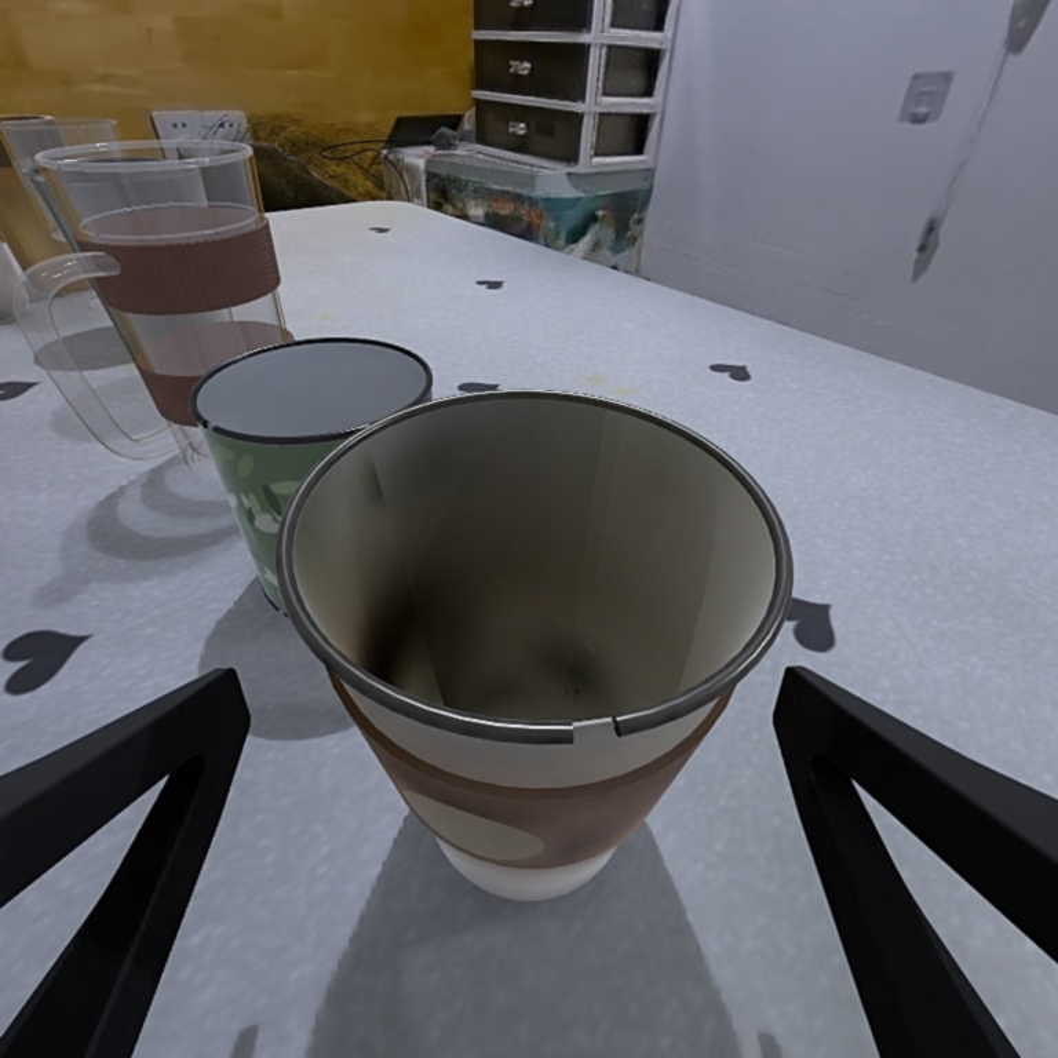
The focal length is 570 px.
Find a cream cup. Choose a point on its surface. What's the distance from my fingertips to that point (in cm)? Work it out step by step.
Where the fingertips would meet: at (511, 692), depth: about 10.6 cm
Cream cup: at (539, 580), depth: about 15.5 cm
Ahead = object depth - fingertip depth = 15.5 - 10.6 = 4.9 cm
Right of the fingertips: about 0.6 cm
Down from the fingertips: about -1.6 cm
Straight-line distance = sqrt(ahead^2 + right^2 + down^2) = sqrt(4.9^2 + 0.6^2 + (-1.6)^2) = 5.2 cm
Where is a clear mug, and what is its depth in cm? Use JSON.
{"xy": [164, 207], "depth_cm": 19.7}
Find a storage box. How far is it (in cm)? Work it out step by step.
Position in the image: (493, 168)
Edge pixels: (425, 167), (644, 182)
Size in pixels = sqrt((644 - 425)^2 + (182 - 167)^2) = 220 px
Actual size: about 42.9 cm
Depth = focal length * actual size / size in pixels = 570 * 42.9 / 220 = 111.2 cm
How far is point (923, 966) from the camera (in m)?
0.077
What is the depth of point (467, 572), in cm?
14.9
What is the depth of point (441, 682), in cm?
15.8
